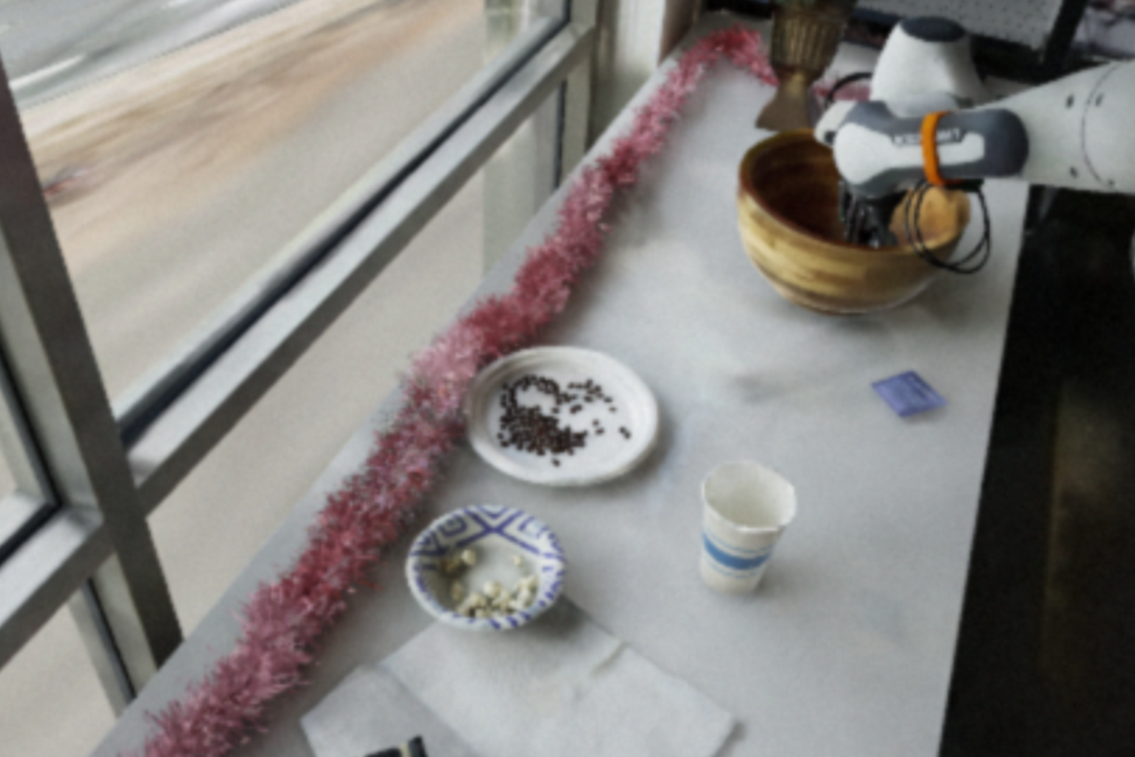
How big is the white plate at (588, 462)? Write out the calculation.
Actual size: about 21.7 cm
Edges: (466, 416), (661, 416)
Size in pixels = 661 - 466 = 195 px
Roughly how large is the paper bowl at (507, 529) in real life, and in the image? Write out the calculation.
Actual size: about 15.1 cm
Edges: (405, 568), (566, 568)
Size in pixels = 566 - 405 = 161 px
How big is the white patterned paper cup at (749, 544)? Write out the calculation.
Actual size: about 13.0 cm
Edges: (749, 460), (749, 592)
Size in pixels = 592 - 460 = 132 px
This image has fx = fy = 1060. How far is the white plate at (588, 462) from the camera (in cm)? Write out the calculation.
Distance = focal length * actual size / size in pixels = 1060 * 21.7 / 195 = 118.0 cm
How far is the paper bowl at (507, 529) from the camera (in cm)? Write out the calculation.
Distance = focal length * actual size / size in pixels = 1060 * 15.1 / 161 = 99.4 cm
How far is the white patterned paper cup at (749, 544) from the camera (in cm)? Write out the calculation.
Distance = focal length * actual size / size in pixels = 1060 * 13.0 / 132 = 104.4 cm
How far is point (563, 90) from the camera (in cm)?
197.2
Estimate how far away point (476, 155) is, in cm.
154.5
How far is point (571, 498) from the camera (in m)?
1.120
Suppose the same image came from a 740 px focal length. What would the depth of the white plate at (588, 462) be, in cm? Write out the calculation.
Distance = focal length * actual size / size in pixels = 740 * 21.7 / 195 = 82.3 cm
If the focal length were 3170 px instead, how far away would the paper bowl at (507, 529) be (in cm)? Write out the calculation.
Distance = focal length * actual size / size in pixels = 3170 * 15.1 / 161 = 297.3 cm
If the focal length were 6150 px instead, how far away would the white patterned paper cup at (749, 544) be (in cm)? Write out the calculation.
Distance = focal length * actual size / size in pixels = 6150 * 13.0 / 132 = 605.7 cm
